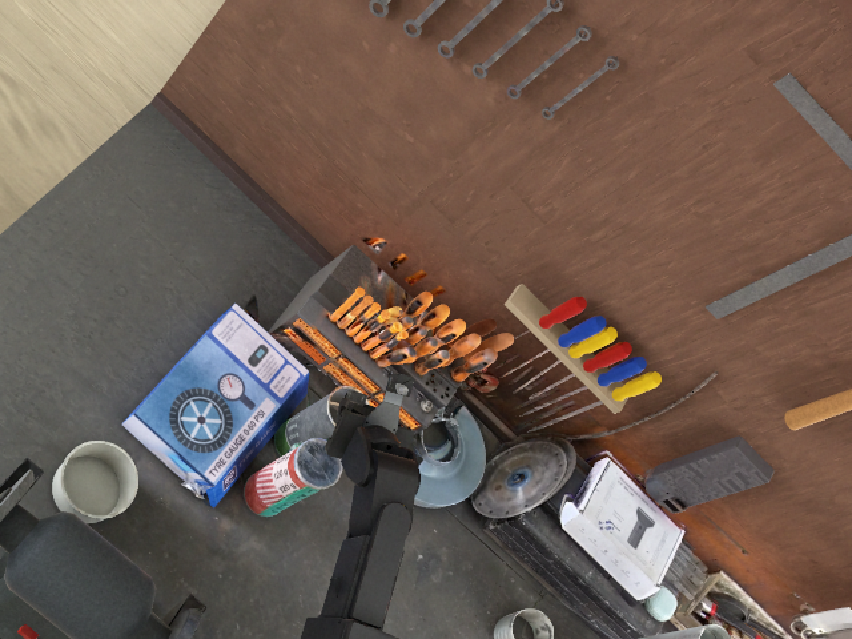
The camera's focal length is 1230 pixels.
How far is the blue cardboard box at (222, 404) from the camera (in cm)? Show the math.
Real size ≈ 24.8 cm
Opposite edges: (167, 465), (279, 343)
Size in pixels = √((279 - 167)² + (465 - 343)²) = 166 px
Depth = focal length · real size / size in pixels = 1230 · 24.8 / 166 = 183.8 cm
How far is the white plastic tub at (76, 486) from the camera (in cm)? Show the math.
Real size ≈ 10.3 cm
Opposite edges: (62, 464), (132, 500)
Size in pixels = √((132 - 62)² + (500 - 464)²) = 79 px
Depth = focal length · real size / size in pixels = 1230 · 10.3 / 79 = 160.4 cm
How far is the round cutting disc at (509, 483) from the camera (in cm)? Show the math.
Real size ≈ 16.7 cm
Opposite edges: (471, 503), (565, 456)
Size in pixels = √((565 - 471)² + (503 - 456)²) = 105 px
Depth = focal length · real size / size in pixels = 1230 · 16.7 / 105 = 195.6 cm
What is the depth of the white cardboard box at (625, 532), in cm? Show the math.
Real size ≈ 18.7 cm
Opposite edges: (580, 488), (666, 571)
Size in pixels = √((666 - 580)² + (571 - 488)²) = 120 px
Depth = focal length · real size / size in pixels = 1230 · 18.7 / 120 = 191.7 cm
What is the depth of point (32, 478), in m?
1.45
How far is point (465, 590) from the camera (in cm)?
191.8
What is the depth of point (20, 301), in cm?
170.1
